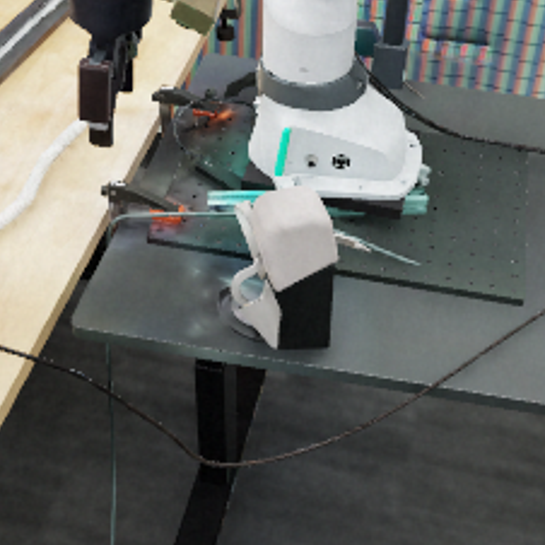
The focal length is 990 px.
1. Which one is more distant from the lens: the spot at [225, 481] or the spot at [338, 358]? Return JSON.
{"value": "spot at [225, 481]"}
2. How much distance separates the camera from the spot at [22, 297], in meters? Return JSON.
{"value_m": 1.17}
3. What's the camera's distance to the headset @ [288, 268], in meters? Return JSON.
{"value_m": 1.00}
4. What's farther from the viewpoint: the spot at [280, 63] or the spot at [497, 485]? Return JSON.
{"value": "spot at [497, 485]"}
